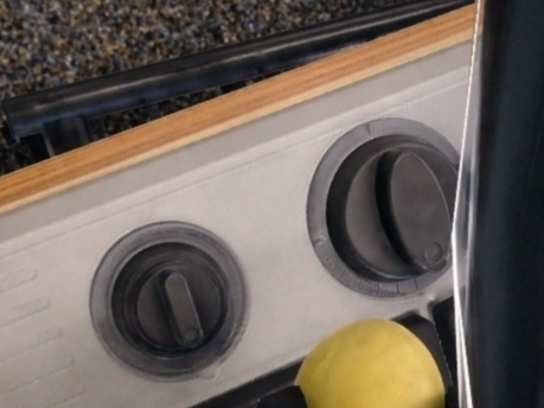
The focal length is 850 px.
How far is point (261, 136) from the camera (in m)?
0.267
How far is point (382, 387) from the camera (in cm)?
16.4
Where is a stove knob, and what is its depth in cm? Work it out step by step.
Location: (168, 289)
Endpoints: (111, 300), (228, 300)
Size in pixels = 228 − 111 = 117 px
Real size ≈ 3.5 cm
Distance = focal length × real size / size in pixels = 850 × 3.5 / 117 = 25.4 cm
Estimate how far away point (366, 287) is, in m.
0.279
